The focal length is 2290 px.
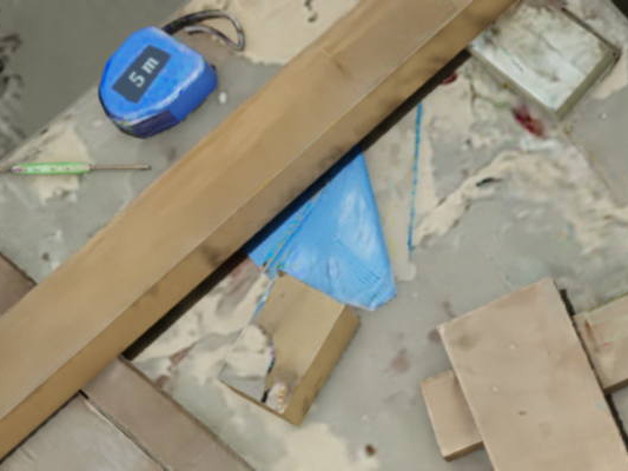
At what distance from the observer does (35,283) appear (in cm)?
149.6

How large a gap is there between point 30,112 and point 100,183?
0.926 m

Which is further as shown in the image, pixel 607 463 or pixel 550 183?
pixel 550 183

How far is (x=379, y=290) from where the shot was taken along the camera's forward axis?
1.453 m

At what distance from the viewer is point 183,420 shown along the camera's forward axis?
143.5 centimetres

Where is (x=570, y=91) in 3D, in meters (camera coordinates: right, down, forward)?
(0.162, -0.091, 1.444)

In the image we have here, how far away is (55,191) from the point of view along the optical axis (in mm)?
1543

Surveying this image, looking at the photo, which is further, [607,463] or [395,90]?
[395,90]

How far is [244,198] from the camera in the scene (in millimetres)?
1429

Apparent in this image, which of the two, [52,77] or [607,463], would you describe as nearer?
[607,463]

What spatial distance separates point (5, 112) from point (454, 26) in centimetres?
109.2

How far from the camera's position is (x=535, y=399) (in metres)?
1.369

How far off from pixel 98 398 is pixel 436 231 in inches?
9.44

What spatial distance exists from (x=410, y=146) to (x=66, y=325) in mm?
251

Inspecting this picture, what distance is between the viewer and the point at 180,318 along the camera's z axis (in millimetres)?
1487

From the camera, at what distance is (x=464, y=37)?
146.2cm

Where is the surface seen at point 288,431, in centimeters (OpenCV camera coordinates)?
(-1.6, 12.3, 144.1)
